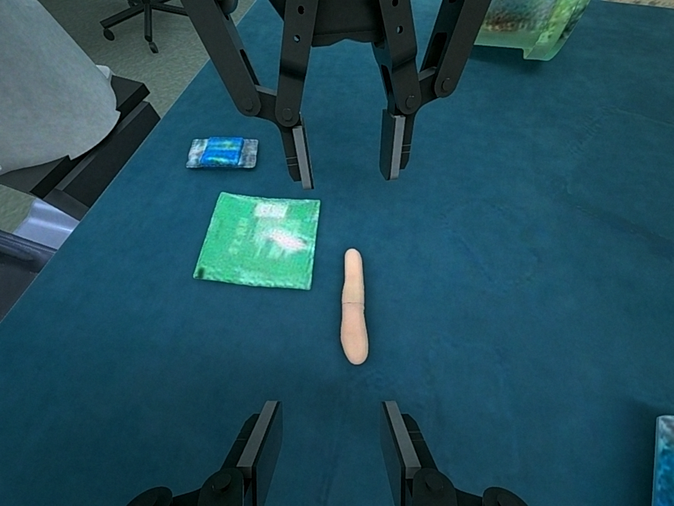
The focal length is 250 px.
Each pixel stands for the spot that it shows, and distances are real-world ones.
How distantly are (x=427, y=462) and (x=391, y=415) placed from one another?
2.1 centimetres

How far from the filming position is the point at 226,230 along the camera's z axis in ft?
0.742

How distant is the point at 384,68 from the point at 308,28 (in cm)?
5.0

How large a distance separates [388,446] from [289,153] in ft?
0.492

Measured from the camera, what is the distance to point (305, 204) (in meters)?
0.239

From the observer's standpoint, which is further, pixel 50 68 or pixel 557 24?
pixel 557 24

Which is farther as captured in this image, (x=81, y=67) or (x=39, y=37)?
(x=81, y=67)

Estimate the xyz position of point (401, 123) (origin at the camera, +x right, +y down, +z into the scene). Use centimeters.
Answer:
(3.5, -7.1, 13.8)

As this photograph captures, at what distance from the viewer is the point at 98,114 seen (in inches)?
10.49

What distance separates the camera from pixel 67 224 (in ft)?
2.100

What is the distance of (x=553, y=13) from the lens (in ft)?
0.832

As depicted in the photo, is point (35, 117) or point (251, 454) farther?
point (35, 117)

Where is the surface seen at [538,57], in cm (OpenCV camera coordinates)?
(24.4, -23.7, 30.7)

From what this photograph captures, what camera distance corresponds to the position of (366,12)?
0.353 ft

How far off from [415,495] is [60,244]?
2.945 feet

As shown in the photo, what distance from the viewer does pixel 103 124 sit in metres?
0.271

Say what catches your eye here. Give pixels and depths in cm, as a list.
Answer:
- blue wrapped candy (239,155): 25.8 cm
- peach rounded cylinder (354,258): 20.5 cm
- green flat packet (256,244): 21.9 cm

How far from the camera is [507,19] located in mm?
279
